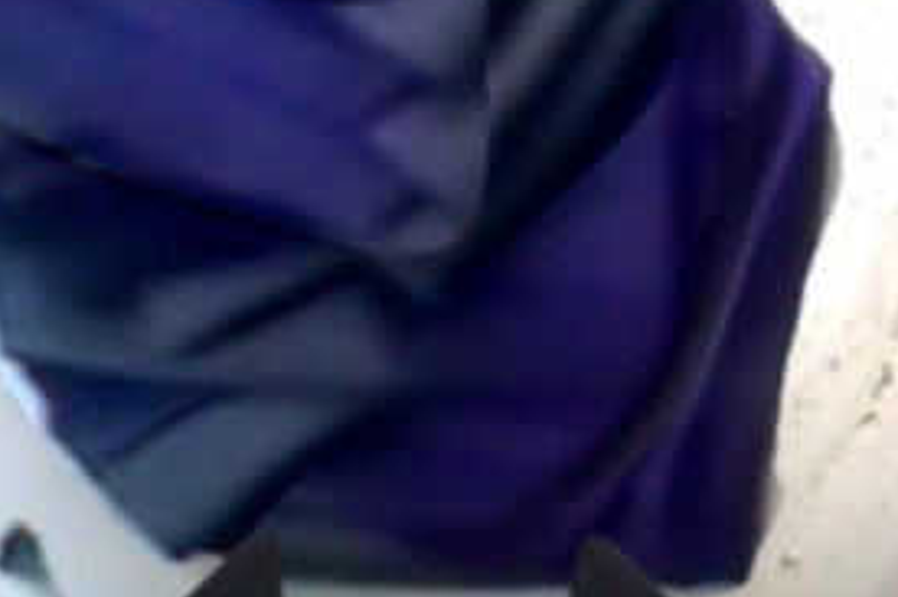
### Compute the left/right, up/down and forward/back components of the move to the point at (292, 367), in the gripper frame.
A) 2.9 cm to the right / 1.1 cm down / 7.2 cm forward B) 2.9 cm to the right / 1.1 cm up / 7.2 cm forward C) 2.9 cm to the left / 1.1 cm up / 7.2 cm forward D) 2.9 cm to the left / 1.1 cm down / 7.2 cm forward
D

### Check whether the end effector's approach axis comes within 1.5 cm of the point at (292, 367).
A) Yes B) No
B

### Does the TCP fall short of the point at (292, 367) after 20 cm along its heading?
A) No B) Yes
A

